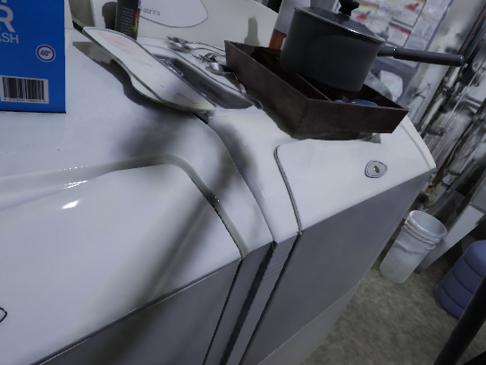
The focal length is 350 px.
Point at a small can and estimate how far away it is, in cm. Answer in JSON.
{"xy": [128, 0], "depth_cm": 66.6}
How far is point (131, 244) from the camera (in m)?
0.34
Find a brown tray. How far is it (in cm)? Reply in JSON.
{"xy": [311, 108], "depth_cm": 55.8}
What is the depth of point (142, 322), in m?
0.35
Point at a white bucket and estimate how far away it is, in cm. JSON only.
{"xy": [419, 242], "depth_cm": 174.8}
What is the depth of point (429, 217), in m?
1.85
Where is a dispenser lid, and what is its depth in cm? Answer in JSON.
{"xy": [176, 95], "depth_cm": 51.4}
